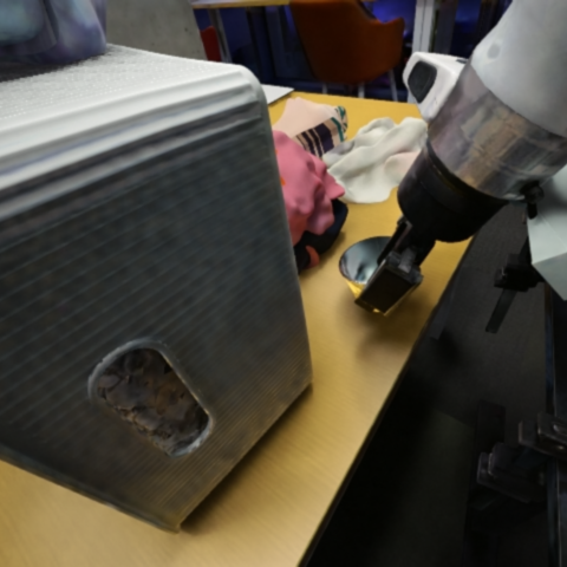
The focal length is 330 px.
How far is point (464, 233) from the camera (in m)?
0.25
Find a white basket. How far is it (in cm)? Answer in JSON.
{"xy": [71, 163], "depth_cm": 10.6}
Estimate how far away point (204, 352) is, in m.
0.19
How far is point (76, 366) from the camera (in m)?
0.13
